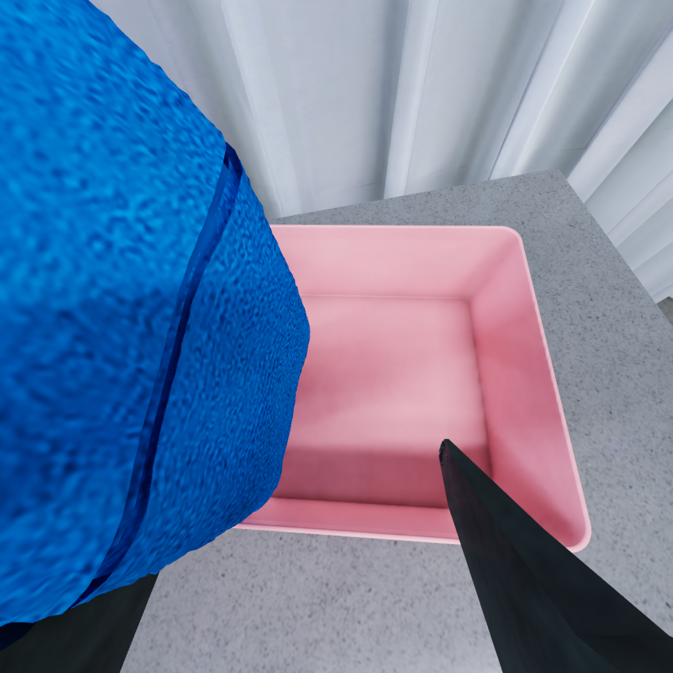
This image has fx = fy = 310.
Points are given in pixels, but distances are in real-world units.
[INFO] dist the spot at pixel <328, 310> to the spot at pixel <620, 272>: 34 cm
[INFO] 3D distance between the spot at pixel <450, 520> and the spot at pixel <265, 527>: 13 cm
[INFO] lens-to-spot at pixel <328, 310> distance: 36 cm
[INFO] estimated depth of the spot at pixel <321, 560>: 26 cm
